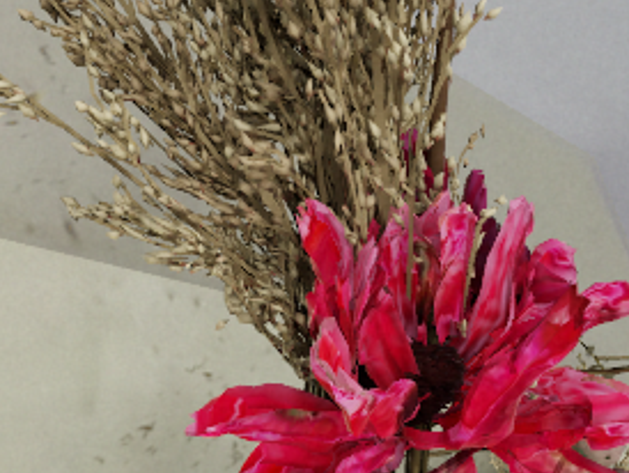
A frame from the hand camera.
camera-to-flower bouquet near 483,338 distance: 8.0 centimetres
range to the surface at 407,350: 7.0 centimetres
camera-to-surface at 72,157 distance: 34.8 centimetres
